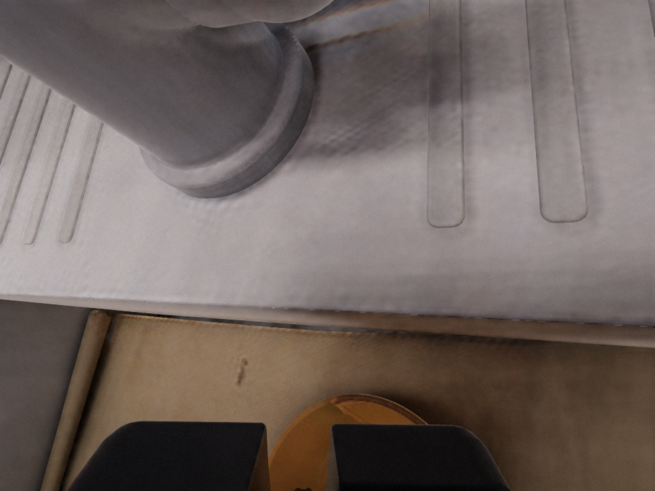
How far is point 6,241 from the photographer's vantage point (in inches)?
4.72

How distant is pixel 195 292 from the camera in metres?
0.08

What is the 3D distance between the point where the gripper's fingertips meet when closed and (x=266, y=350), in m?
0.07

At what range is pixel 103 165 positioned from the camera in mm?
110

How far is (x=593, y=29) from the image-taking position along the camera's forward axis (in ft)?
0.21

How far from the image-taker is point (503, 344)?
0.14m

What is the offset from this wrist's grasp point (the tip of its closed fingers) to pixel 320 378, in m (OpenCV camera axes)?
(0.006, -0.035, 0.029)

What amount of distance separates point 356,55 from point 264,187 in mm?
37

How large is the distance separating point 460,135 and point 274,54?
4.3cm

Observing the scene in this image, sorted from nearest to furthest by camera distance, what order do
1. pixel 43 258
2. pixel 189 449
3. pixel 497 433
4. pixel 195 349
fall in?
pixel 189 449, pixel 43 258, pixel 497 433, pixel 195 349

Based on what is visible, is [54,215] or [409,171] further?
[54,215]

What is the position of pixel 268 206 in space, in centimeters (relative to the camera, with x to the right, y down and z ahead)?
(-1.3, -0.9, 8.1)

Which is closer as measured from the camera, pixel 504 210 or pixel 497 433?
pixel 504 210

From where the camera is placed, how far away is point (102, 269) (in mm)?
97

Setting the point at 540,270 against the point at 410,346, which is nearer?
the point at 540,270

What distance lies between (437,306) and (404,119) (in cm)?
3.8

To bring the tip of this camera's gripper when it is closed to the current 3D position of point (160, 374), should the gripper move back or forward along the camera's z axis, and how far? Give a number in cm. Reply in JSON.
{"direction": "forward", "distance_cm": 6.9}

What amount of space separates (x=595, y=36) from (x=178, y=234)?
0.10m

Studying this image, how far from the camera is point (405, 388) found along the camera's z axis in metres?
0.15

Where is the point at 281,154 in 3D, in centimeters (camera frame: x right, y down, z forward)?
(-1.1, -2.1, 8.2)

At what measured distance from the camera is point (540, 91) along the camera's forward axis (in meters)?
0.06

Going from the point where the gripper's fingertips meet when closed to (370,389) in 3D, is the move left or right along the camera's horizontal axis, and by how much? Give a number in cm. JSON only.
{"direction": "right", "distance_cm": 2.8}

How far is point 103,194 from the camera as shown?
10.6 cm

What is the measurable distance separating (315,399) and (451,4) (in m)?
0.15

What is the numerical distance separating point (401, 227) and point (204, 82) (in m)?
0.04

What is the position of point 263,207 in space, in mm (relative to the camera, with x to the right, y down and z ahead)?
(-14, -9, 82)

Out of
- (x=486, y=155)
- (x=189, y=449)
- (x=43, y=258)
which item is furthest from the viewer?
(x=43, y=258)
